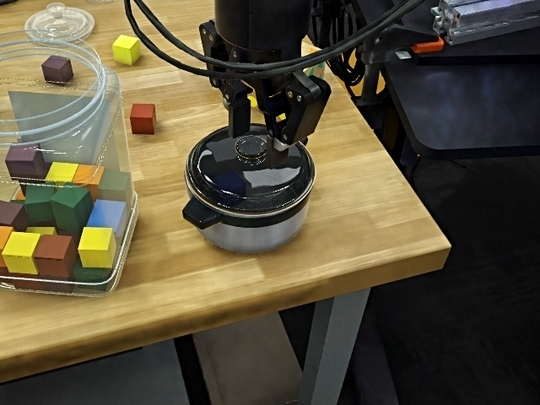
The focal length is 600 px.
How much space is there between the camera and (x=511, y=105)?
0.70 m

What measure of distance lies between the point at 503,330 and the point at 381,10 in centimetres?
89.2

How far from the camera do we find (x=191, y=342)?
1346 mm

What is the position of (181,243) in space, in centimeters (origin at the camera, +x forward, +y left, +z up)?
(58.8, 8.6, -4.0)

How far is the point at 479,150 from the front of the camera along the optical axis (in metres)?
0.65

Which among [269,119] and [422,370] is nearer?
[269,119]

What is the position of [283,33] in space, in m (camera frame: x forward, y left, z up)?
(0.443, -0.010, 0.124)

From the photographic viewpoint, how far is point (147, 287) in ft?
1.81

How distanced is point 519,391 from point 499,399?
2.12 inches

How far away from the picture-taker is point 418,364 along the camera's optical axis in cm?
133.7

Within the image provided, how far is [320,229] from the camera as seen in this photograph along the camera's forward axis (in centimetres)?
61.0

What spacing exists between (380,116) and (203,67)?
24.3 cm

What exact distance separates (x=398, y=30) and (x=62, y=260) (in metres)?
0.47

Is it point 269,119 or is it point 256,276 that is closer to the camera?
point 269,119

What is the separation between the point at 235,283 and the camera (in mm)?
558

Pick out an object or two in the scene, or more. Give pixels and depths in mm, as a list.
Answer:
- yellow block (127, 51): 775 mm
- red block (143, 121): 681 mm

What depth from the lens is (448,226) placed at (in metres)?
1.63

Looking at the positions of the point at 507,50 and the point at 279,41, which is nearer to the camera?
the point at 279,41
